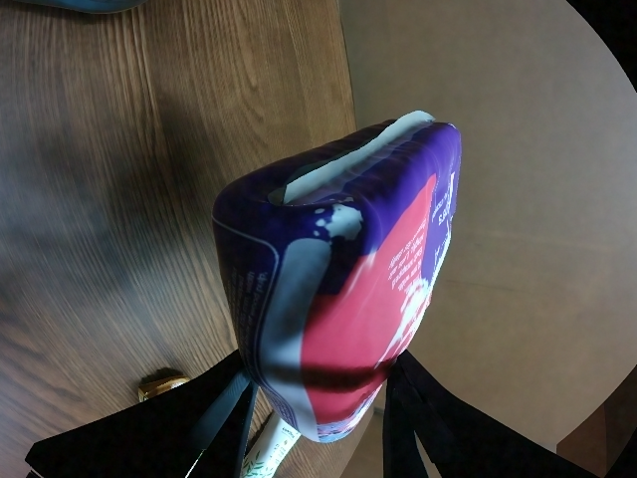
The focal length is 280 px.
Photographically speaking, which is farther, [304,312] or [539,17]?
[539,17]

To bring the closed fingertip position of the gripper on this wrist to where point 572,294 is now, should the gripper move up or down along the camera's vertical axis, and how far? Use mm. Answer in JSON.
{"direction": "down", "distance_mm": 68}

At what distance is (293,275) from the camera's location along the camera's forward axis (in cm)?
5.2

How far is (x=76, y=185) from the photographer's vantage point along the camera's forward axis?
0.427 ft

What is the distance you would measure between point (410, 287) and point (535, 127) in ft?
1.467

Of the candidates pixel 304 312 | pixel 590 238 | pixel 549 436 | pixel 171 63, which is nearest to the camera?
pixel 304 312

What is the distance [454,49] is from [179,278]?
48.9 cm

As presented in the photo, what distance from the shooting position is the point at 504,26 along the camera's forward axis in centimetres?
27.1

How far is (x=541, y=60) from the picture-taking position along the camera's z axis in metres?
0.266

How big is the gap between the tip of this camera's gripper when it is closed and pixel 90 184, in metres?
0.179

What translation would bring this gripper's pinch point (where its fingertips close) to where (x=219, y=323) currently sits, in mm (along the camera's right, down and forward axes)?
(-101, 41, 165)

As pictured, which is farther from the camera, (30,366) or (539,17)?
(539,17)

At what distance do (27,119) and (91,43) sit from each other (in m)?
0.069

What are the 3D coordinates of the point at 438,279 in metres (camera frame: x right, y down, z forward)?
(0.252, 0.085, 0.544)

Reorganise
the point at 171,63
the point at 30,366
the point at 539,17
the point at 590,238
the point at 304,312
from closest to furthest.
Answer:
the point at 304,312, the point at 30,366, the point at 171,63, the point at 539,17, the point at 590,238

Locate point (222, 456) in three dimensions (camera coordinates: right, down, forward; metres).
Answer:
(-0.029, 0.066, 0.063)

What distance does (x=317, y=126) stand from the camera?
1.217 feet

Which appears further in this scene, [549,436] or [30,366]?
[549,436]

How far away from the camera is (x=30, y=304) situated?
0.104 meters

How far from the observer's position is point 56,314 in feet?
0.398

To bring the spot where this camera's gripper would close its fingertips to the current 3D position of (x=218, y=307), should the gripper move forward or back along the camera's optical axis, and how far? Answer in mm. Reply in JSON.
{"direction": "forward", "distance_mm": 163}

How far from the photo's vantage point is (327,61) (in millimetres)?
373

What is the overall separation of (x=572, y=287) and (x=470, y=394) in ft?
1.546

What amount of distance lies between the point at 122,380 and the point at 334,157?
0.753ft

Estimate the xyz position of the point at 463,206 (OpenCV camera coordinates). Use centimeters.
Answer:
(26.0, -5.8, 45.0)

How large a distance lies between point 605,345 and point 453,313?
431 mm

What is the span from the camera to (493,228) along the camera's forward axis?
17.16 inches
